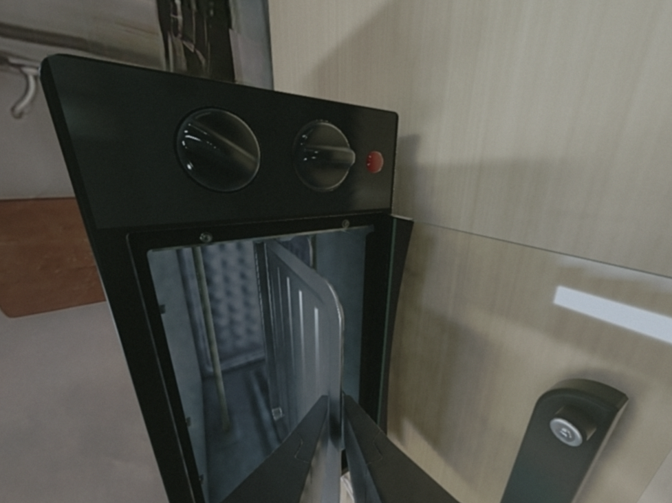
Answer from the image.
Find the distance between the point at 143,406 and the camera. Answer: 128 millimetres.
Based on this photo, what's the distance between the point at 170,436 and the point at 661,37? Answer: 287 millimetres.
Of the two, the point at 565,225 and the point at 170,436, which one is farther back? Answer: The point at 170,436.
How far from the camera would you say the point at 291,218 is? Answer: 145 millimetres.
